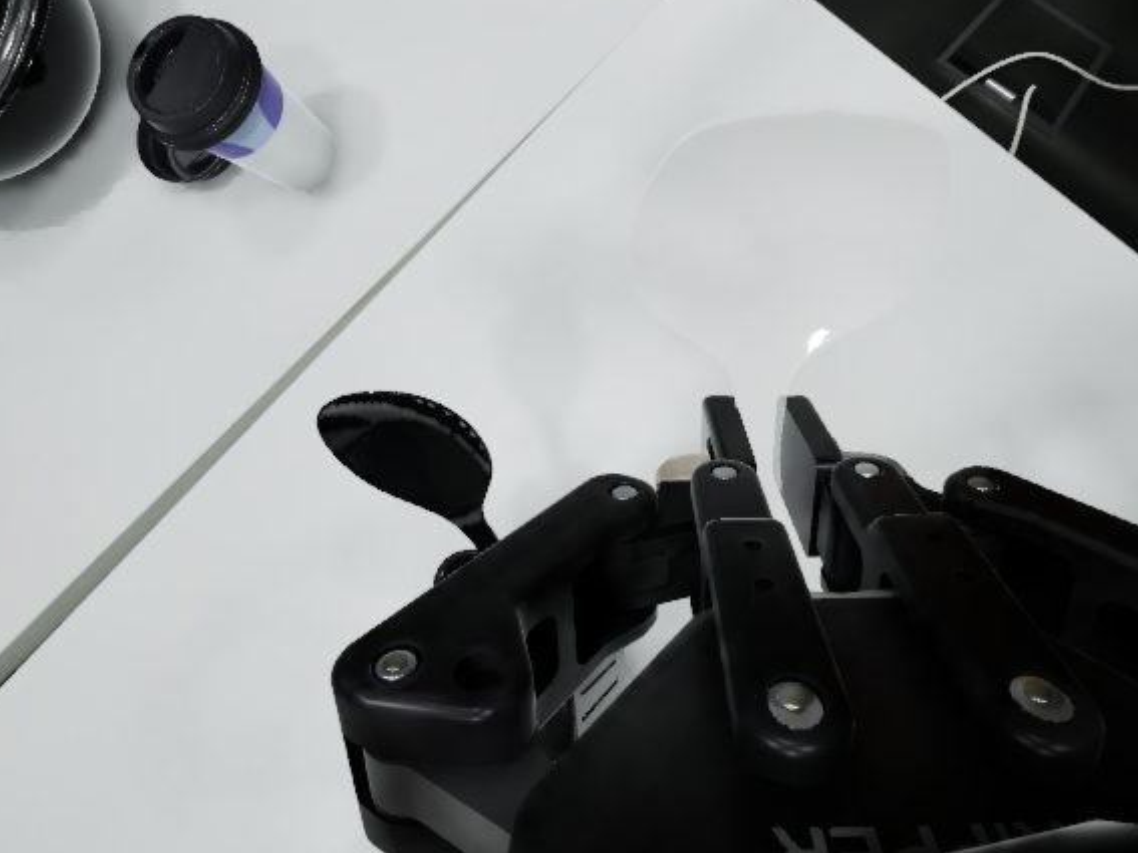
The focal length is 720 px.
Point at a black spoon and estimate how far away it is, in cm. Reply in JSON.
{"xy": [372, 438], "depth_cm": 27.5}
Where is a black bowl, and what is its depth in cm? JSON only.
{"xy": [49, 79], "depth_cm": 49.6}
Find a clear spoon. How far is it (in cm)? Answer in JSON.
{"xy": [731, 265], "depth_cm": 14.9}
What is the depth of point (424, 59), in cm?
50.5
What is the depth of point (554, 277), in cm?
46.1
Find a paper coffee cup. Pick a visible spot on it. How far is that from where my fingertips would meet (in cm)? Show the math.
Where the fingertips would meet: pixel (752, 432), depth ≈ 17.4 cm
Paper coffee cup: pixel (271, 125), depth ≈ 44.4 cm
Ahead = object depth − fingertip depth = 44.4 − 17.4 = 27.0 cm
Right of the fingertips ≈ -26.2 cm
Down from the fingertips ≈ -18.0 cm
Total distance = √(ahead² + right² + down²) = √(27.0² + (-26.2)² + (-18.0)²) = 41.7 cm
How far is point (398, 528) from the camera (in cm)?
46.2
